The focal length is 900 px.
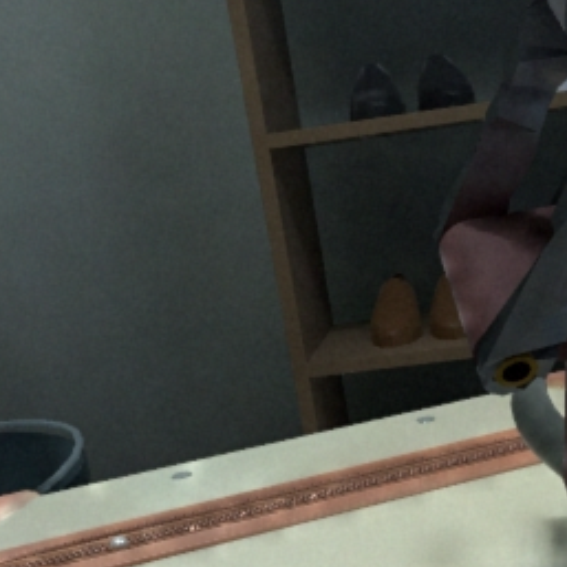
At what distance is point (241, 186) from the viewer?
1.796m

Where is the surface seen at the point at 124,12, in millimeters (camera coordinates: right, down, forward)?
(-279, -483, 1789)

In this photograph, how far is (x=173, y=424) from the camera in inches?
74.68

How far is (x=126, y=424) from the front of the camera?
191.5cm

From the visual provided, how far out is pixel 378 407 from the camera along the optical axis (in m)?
1.811

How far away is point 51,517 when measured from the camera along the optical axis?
14.97 inches

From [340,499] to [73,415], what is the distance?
5.505 ft

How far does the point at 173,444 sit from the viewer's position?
6.246 ft

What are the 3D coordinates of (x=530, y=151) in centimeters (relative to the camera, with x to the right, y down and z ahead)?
(3.5, -1.9, 12.8)

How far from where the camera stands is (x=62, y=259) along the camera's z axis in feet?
6.181

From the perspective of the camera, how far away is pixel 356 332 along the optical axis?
167.5 centimetres

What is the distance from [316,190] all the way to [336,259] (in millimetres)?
134

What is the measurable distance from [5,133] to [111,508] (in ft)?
5.241

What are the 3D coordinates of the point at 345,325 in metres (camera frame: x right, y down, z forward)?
(0.122, 0.083, 1.762)

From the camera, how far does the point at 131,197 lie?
6.035ft

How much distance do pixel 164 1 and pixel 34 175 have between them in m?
0.415
